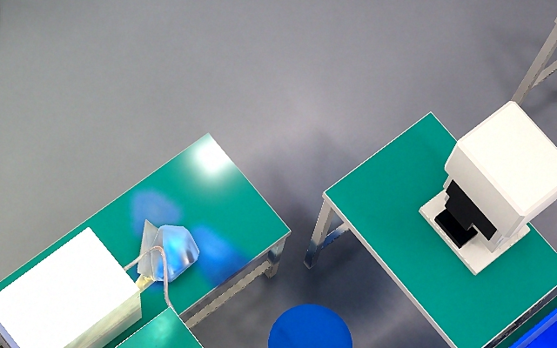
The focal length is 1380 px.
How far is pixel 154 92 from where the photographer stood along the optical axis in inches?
224.56

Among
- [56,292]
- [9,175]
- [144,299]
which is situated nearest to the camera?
[56,292]

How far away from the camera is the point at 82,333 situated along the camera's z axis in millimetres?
4409

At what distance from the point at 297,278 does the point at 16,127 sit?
1290mm

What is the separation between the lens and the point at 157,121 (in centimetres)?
566.0

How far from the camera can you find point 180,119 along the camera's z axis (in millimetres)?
5671

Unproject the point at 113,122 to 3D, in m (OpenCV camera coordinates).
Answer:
(-0.673, -0.211, 5.644)

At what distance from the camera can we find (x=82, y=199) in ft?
18.099

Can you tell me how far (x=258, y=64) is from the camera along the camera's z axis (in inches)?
227.80

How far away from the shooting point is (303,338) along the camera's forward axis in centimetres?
490.3

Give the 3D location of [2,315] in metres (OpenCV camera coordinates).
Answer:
(-0.879, 0.450, 4.402)

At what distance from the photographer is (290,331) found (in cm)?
490.9

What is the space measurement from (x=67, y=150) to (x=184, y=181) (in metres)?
0.788

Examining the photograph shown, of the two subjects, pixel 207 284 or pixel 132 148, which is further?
pixel 132 148

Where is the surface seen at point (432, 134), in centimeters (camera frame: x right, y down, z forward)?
(54.0, -13.8, 483.5)

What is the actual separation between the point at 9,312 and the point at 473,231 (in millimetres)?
1551

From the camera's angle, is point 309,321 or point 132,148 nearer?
point 309,321

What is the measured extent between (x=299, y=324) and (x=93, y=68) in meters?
1.516

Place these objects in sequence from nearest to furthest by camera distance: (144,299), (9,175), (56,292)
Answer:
(56,292) → (144,299) → (9,175)

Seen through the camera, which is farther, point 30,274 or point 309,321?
point 309,321

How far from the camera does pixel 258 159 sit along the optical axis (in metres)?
5.637

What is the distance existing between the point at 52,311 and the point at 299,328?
0.946 metres

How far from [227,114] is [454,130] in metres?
0.947
